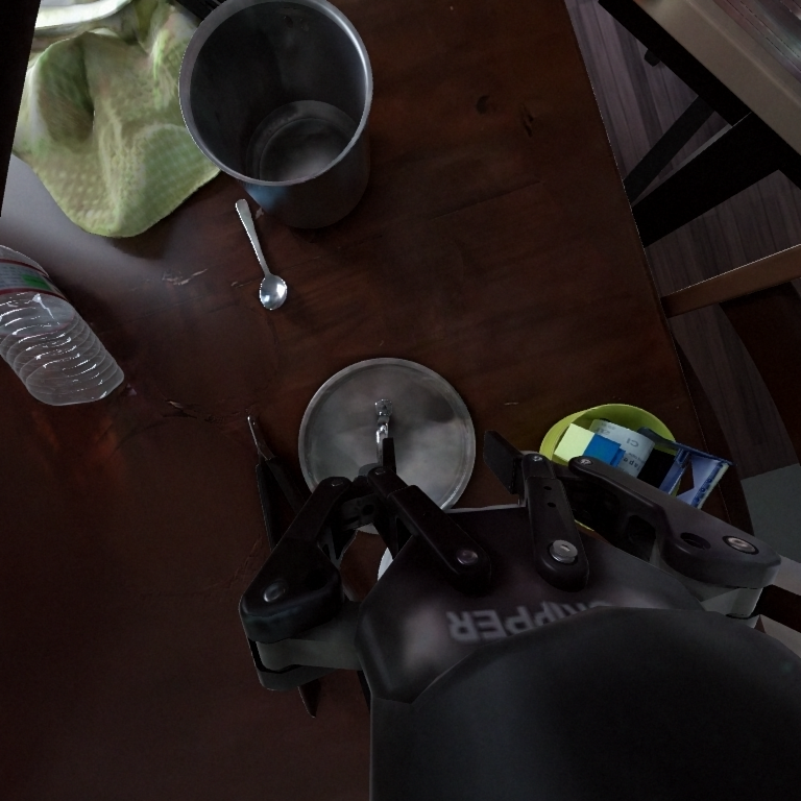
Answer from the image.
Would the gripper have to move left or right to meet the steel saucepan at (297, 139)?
Left.
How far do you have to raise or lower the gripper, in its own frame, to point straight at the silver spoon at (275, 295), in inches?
4.1 inches up.
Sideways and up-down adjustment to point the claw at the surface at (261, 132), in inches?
6.3 inches left / 10.6 inches up.
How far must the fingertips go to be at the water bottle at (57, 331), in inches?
Around 14.5 inches.
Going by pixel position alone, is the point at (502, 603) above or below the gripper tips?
Below.
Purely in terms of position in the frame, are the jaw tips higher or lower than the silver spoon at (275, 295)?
Lower.
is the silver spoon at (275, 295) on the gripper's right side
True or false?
False.
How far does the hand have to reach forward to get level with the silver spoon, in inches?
Around 6.4 inches.
